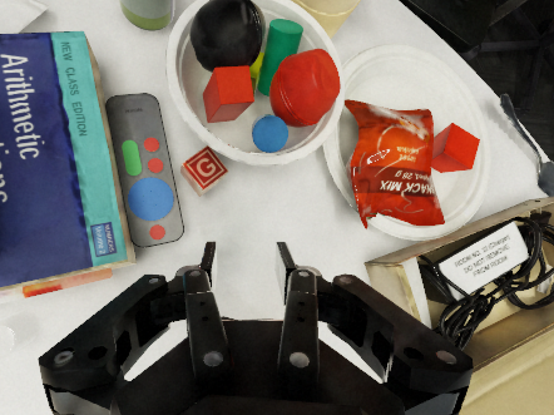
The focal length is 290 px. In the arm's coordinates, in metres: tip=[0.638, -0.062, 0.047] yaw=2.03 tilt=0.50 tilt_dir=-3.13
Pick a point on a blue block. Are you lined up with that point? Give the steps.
Blue block: pixel (265, 128)
Spot straight below the gripper: (221, 252)
Gap right in the picture ≈ 0.025 m
Gap up in the picture ≈ 0.100 m
Picture right, in the arm's axes = (cos(yaw), sin(yaw)) = (cos(2.03), sin(2.03)) = (-0.443, 0.896)
Picture up, in the arm's axes = (-sin(yaw), cos(yaw)) = (-0.896, -0.443)
Move = gap right × picture right + gap up × picture up = 0.025 × (-0.443, 0.896) + 0.100 × (-0.896, -0.443) = (-0.101, -0.022) m
Goal = tip + move = (0.638, -0.062) + (-0.101, -0.022) = (0.537, -0.084) m
Length of the move = √((-0.101)² + (-0.022)²) = 0.103 m
Lined up (within 0.02 m)? 0.103 ≥ 0.02, so no
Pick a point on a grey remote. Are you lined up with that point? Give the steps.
Grey remote: pixel (143, 144)
Spot straight below the gripper: (221, 252)
Gap right in the picture ≈ -0.073 m
Gap up in the picture ≈ 0.096 m
Picture right, in the arm's axes = (cos(yaw), sin(yaw)) = (cos(2.03), sin(2.03)) = (-0.443, 0.896)
Picture up, in the arm's axes = (-sin(yaw), cos(yaw)) = (-0.896, -0.443)
Move = gap right × picture right + gap up × picture up = -0.073 × (-0.443, 0.896) + 0.096 × (-0.896, -0.443) = (-0.054, -0.108) m
Goal = tip + move = (0.638, -0.062) + (-0.054, -0.108) = (0.584, -0.170) m
Length of the move = √((-0.054)² + (-0.108)²) = 0.121 m
Lined up (within 0.02 m)? 0.121 ≥ 0.02, so no
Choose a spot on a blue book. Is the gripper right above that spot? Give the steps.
Blue book: pixel (68, 136)
Spot straight below the gripper: (221, 252)
Gap right in the picture ≈ -0.122 m
Gap up in the picture ≈ 0.086 m
Picture right, in the arm's axes = (cos(yaw), sin(yaw)) = (cos(2.03), sin(2.03)) = (-0.443, 0.896)
Picture up, in the arm's axes = (-sin(yaw), cos(yaw)) = (-0.896, -0.443)
Move = gap right × picture right + gap up × picture up = -0.122 × (-0.443, 0.896) + 0.086 × (-0.896, -0.443) = (-0.023, -0.147) m
Goal = tip + move = (0.638, -0.062) + (-0.023, -0.147) = (0.615, -0.209) m
Length of the move = √((-0.023)² + (-0.147)²) = 0.149 m
Lined up (within 0.02 m)? 0.149 ≥ 0.02, so no
